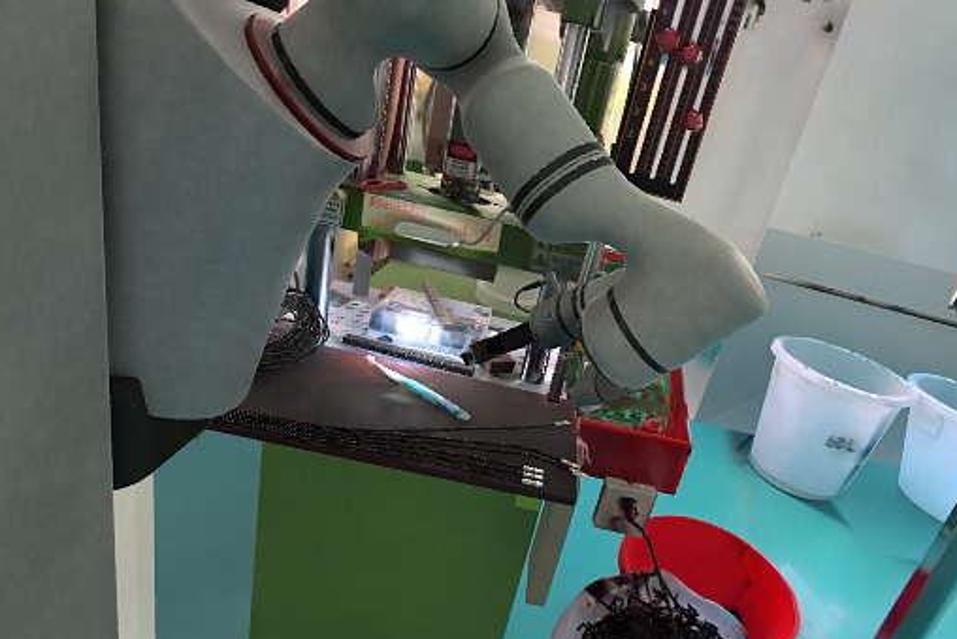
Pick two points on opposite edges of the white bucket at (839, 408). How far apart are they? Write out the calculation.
Real span ≈ 68.1 cm
Edge pixels: (797, 490), (852, 352)
Apparent span = √((852 - 797)² + (490 - 352)²) = 149 px
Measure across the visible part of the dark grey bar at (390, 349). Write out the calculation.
Real span ≈ 21.6 cm
Edge pixels: (342, 337), (474, 372)
Apparent span = √((474 - 342)² + (372 - 337)²) = 137 px
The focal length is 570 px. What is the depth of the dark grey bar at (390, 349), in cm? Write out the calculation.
Depth = focal length · real span / apparent span = 570 · 21.6 / 137 = 89.9 cm
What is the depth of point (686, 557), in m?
1.529
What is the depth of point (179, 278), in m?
0.365
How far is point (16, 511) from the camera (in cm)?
30.7
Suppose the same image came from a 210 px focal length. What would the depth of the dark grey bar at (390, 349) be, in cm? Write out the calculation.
Depth = focal length · real span / apparent span = 210 · 21.6 / 137 = 33.1 cm
